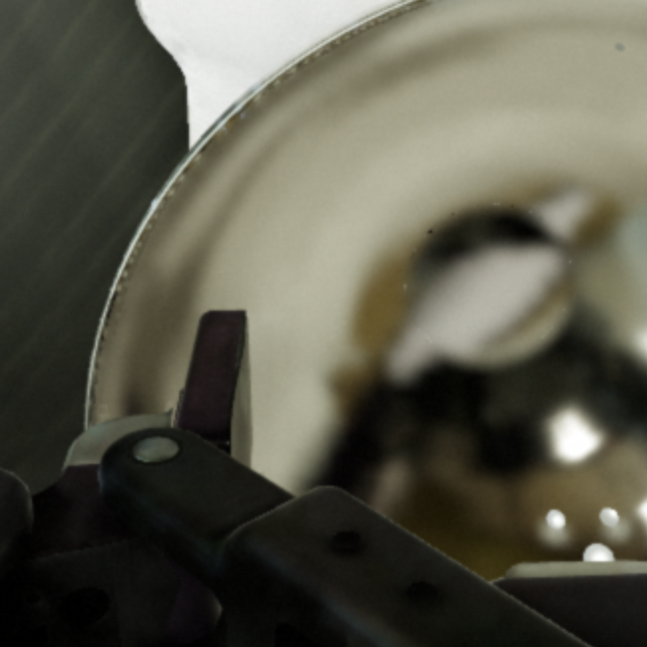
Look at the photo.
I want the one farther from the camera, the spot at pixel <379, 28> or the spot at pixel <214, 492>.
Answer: The spot at pixel <379, 28>
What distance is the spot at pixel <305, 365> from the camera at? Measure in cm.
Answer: 18.2 cm
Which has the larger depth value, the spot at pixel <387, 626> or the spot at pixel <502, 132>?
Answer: The spot at pixel <502, 132>
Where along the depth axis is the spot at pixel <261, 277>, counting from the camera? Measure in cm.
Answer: 17.0 cm
